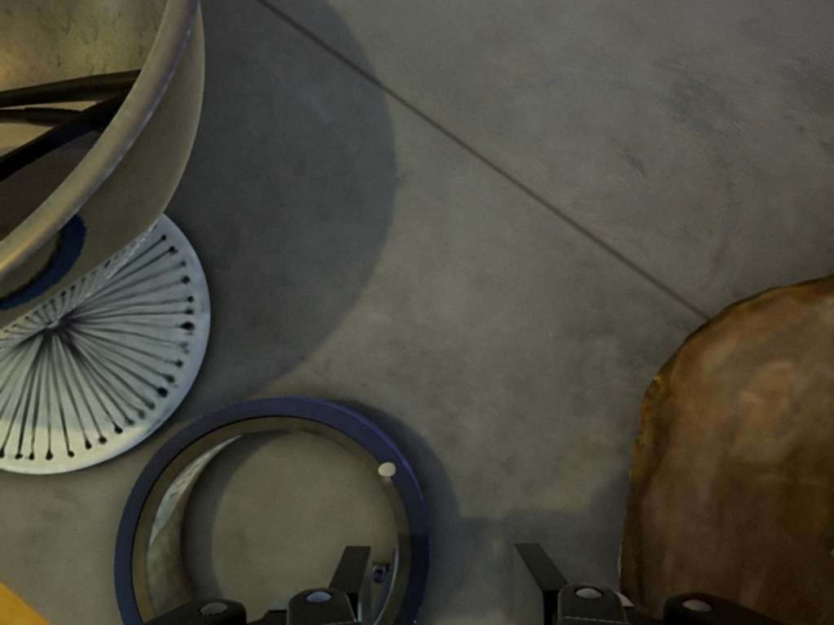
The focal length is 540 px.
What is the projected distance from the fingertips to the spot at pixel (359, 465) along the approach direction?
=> 4 centimeters
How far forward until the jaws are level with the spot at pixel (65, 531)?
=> 4 centimeters
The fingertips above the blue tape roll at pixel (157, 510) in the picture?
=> no
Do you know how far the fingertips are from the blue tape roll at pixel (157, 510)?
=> 9 centimeters
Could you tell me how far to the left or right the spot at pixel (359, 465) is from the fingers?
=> 3 centimeters to the left
